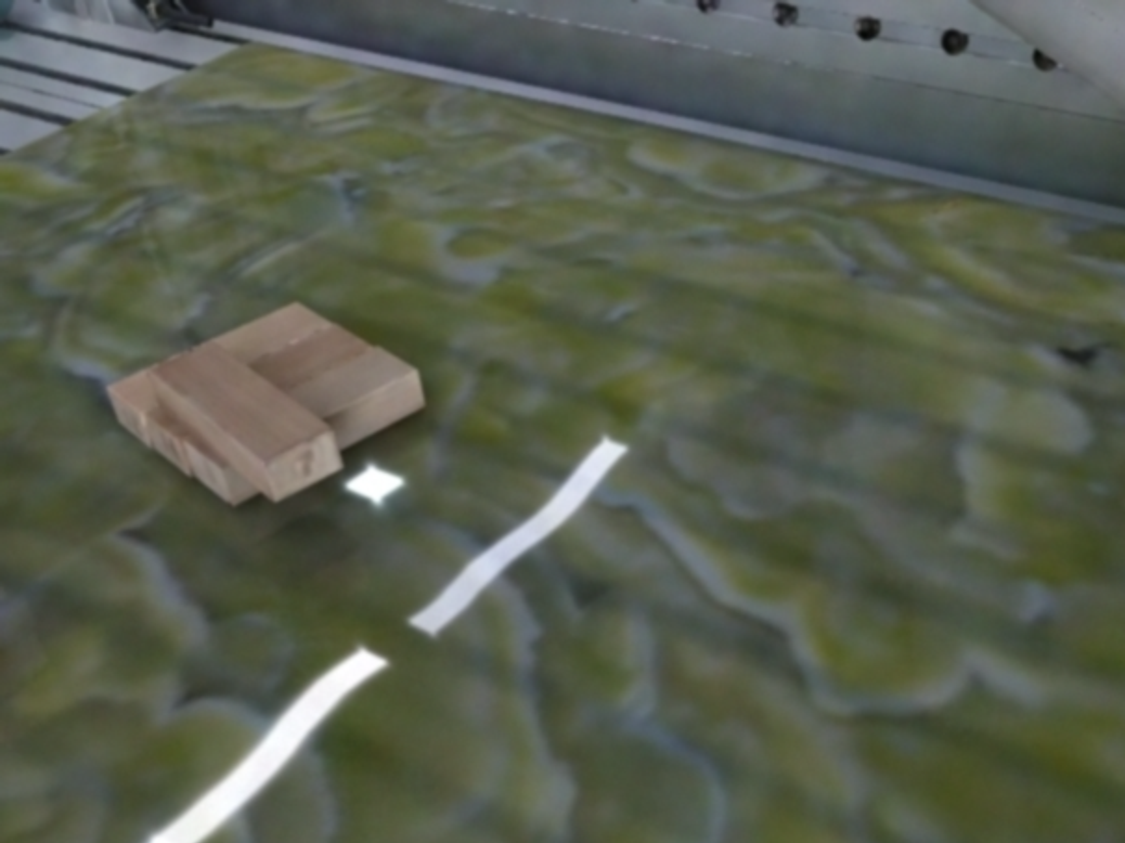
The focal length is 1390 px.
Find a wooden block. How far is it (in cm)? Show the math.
Pixel: (216, 385)
Opposite edges: (215, 454), (272, 384)
Apparent span = sqrt((272 - 215)**2 + (454 - 384)**2) = 90 px
True span ~ 2.8 cm
Distance from the camera = focal length * true span / apparent span = 1390 * 2.8 / 90 = 43.2 cm
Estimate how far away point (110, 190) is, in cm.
62.5
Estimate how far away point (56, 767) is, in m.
0.356
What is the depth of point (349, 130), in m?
0.663
